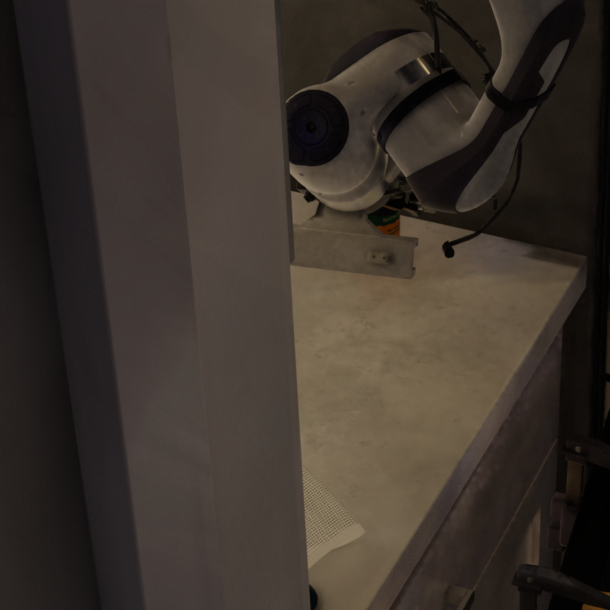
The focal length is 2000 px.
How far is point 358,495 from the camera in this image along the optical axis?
1.867 meters

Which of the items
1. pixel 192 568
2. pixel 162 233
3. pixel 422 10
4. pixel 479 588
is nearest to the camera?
pixel 162 233

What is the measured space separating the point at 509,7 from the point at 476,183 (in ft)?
0.600

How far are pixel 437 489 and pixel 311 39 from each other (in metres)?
0.582

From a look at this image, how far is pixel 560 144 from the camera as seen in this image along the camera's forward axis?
2129mm

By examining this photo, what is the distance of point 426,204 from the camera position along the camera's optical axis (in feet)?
6.011

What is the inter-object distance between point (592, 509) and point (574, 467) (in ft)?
0.178

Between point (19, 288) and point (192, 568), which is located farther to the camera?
point (192, 568)

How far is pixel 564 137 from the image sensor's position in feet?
6.960

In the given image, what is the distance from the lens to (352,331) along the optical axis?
207.7 centimetres

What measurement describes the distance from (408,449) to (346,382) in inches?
4.81

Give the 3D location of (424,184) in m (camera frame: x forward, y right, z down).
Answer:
(1.813, 0.108, -0.109)

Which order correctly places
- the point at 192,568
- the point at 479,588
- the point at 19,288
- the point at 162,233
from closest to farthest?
the point at 19,288, the point at 162,233, the point at 192,568, the point at 479,588

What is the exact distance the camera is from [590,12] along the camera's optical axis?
202.1 centimetres

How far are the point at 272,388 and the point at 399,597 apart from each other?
69.0 centimetres

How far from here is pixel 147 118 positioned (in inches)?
37.34

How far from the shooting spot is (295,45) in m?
2.217

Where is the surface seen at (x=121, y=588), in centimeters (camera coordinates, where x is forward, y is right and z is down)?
(106.6, -9.7, 15.1)

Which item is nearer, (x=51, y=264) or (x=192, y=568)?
(x=51, y=264)

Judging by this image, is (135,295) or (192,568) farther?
(192,568)

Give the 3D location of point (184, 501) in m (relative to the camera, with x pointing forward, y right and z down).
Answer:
(1.086, -0.065, 0.106)

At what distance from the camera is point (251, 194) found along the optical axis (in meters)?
1.133

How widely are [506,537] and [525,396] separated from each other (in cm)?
16.6
